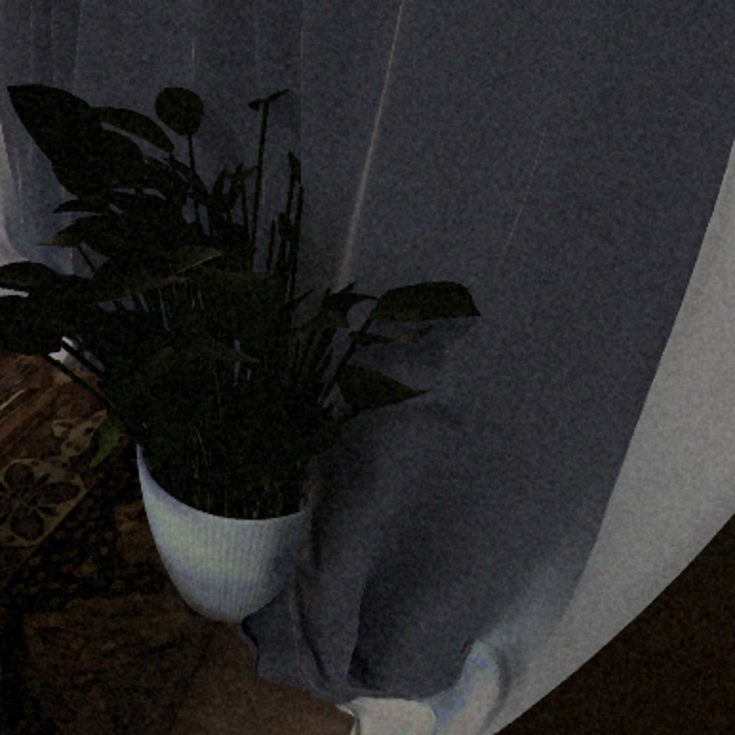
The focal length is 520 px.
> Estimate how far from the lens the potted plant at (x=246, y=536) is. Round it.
approx. 0.29m
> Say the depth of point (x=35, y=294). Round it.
approx. 0.20m
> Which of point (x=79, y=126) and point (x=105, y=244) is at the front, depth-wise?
point (x=79, y=126)
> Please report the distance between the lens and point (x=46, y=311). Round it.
approx. 0.19m
